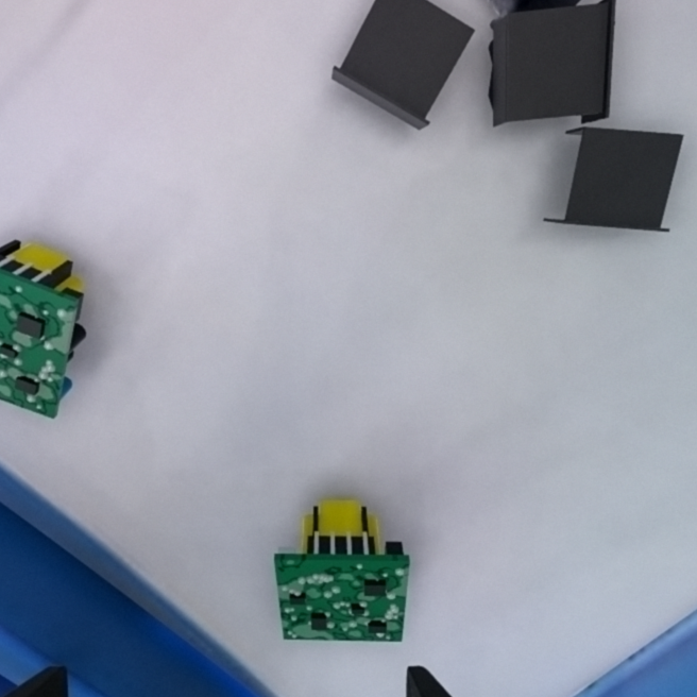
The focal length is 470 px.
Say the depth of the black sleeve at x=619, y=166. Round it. about 4 in
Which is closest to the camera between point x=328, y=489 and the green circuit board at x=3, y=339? the green circuit board at x=3, y=339
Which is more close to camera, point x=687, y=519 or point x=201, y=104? point x=201, y=104
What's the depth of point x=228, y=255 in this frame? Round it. about 5 in
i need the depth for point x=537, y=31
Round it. about 4 in
